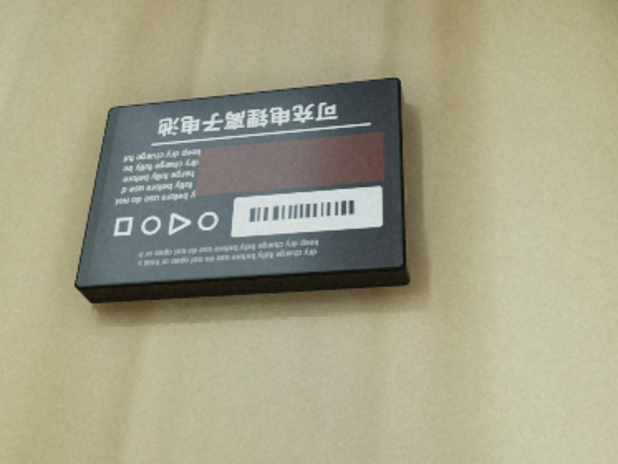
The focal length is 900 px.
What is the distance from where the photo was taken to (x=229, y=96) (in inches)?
8.44

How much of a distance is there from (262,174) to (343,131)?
0.068ft

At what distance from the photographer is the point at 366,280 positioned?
189 millimetres

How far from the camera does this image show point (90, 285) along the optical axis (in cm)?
19.8

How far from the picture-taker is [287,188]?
0.199 m

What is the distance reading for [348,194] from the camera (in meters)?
0.194

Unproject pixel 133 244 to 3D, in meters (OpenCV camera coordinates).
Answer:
(-0.039, 0.002, 0.200)

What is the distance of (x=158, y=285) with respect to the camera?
195 mm

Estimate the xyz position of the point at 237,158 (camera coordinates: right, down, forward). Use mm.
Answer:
(-16, -17, 205)

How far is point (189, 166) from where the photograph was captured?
0.207 meters

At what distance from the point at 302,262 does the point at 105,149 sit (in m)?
0.060

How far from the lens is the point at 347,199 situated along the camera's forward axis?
0.194m

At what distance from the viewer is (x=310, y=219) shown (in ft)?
0.635

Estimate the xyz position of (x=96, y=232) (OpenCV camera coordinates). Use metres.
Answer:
(-0.048, 0.000, 0.204)
